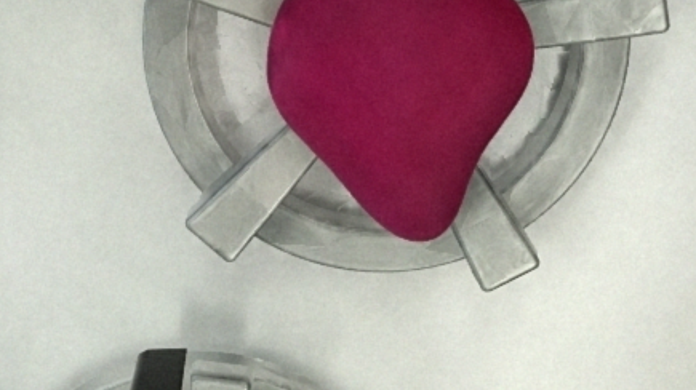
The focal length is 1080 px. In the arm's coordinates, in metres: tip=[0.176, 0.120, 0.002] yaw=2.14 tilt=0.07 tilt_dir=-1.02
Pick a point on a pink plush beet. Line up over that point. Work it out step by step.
Pink plush beet: pixel (439, 39)
Spot straight below the gripper: (422, 190)
Error right in the picture ≈ 0.002 m
Error up in the picture ≈ 0.035 m
Picture right, in the arm's axes = (cos(yaw), sin(yaw)) = (cos(2.14), sin(2.14)) = (-0.539, 0.842)
Picture up, in the arm's axes = (-sin(yaw), cos(yaw)) = (-0.842, -0.539)
Move = error right × picture right + error up × picture up = 0.002 × (-0.539, 0.842) + 0.035 × (-0.842, -0.539) = (-0.031, -0.017) m
New position = tip + move = (0.176, 0.120) + (-0.031, -0.017) = (0.145, 0.103) m
Length of the move = √((-0.031)² + (-0.017)²) = 0.035 m
Lined up before the move (within 0.02 m)? 0.035 ≥ 0.02, so no
